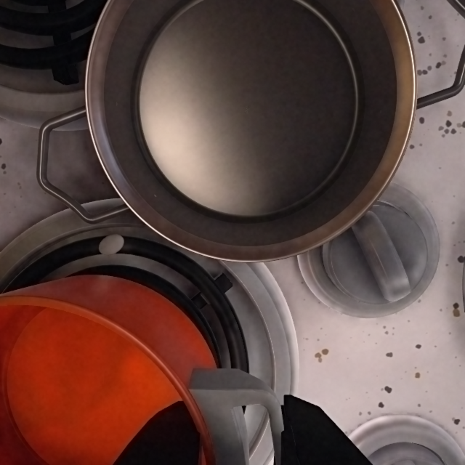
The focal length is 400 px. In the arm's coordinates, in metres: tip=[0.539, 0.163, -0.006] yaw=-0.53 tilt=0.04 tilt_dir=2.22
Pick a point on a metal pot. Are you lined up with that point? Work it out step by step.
Metal pot: pixel (253, 176)
Where the gripper would land: (243, 384)
Gap right in the image ≈ 0.004 m
Gap up in the image ≈ 0.075 m
Image right, in the arm's axes = (cos(yaw), sin(yaw)) = (cos(-0.53), sin(-0.53)) = (0.863, -0.506)
Image up, in the arm's axes = (-sin(yaw), cos(yaw)) = (0.506, 0.863)
Move = gap right × image right + gap up × image up = 0.004 × (0.863, -0.506) + 0.075 × (0.506, 0.863) = (0.041, 0.063) m
Goal = tip + move = (0.539, 0.163) + (0.041, 0.063) = (0.580, 0.226) m
Distance to move = √(0.041² + 0.063²) = 0.075 m
Lined up (within 0.02 m)? 0.075 ≥ 0.02, so no
